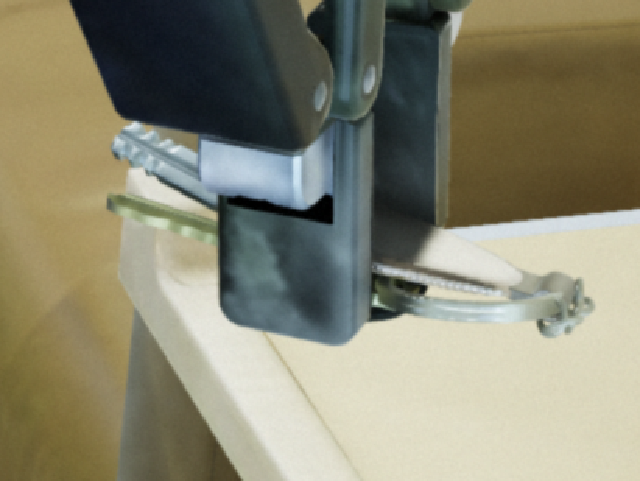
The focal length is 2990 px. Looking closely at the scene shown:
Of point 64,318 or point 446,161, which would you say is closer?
point 446,161

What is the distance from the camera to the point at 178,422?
104.6cm

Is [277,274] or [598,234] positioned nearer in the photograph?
[277,274]

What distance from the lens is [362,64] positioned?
40.4 cm

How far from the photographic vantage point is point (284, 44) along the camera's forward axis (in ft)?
1.231

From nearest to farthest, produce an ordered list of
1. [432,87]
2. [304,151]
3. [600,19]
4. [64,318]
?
[304,151]
[432,87]
[600,19]
[64,318]

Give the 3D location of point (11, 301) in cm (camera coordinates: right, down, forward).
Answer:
(-13.3, 2.6, 129.1)

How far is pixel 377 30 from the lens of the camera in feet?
1.334

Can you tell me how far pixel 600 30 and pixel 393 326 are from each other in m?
0.209

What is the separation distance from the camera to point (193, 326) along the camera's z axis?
0.808 m

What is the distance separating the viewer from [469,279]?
1.440 feet

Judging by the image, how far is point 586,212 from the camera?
3.365 feet

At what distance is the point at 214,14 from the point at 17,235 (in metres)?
0.962

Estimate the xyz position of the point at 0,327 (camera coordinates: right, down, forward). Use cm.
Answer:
(-13.8, 3.8, 128.7)

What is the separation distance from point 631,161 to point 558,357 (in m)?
0.214

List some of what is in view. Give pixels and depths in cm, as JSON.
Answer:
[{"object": "keys", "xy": [402, 287], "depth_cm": 44.6}]

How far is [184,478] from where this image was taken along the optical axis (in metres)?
1.049

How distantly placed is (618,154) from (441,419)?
0.253m
